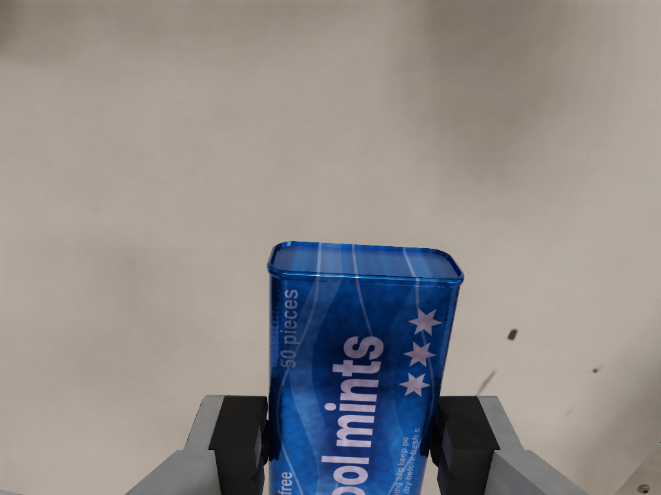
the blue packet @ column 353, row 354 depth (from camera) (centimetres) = 9
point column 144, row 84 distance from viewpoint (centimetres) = 19
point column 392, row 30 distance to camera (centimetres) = 18
